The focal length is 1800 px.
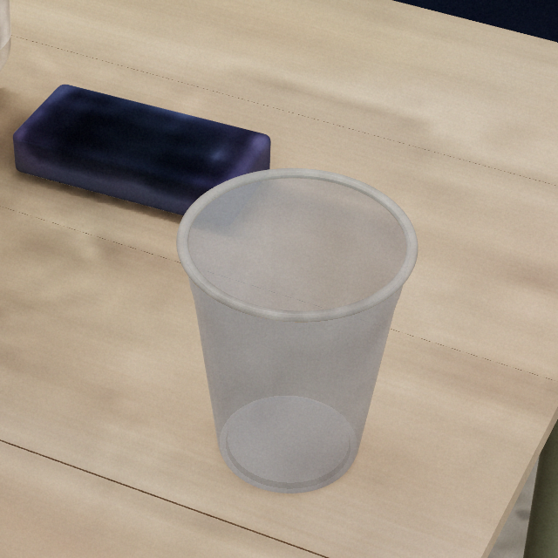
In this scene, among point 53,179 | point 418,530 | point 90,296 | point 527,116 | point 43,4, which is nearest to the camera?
point 418,530

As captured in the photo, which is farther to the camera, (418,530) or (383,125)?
(383,125)

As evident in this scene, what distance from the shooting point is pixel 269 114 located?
1.07 meters

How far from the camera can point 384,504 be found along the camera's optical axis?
834 mm

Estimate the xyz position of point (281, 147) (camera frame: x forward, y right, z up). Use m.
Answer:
(1.049, 0.001, 0.077)

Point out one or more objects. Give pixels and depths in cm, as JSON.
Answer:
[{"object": "dark rectangular block", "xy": [95, 126], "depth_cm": 101.3}, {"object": "translucent cup", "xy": [317, 328], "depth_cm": 75.0}]

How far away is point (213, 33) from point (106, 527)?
1.388ft

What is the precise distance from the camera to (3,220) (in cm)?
98.8

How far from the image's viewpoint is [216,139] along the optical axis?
1007 mm

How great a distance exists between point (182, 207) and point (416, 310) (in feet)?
0.48

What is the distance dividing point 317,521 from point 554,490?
409 mm

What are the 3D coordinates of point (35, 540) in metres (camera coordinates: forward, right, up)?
(0.810, -0.110, -0.118)

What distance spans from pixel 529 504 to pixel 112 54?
560 mm

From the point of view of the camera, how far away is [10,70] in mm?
1102

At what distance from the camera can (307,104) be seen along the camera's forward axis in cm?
108.4

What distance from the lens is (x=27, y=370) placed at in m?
0.90

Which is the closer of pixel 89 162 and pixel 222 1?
pixel 89 162

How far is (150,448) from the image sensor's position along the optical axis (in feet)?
2.81
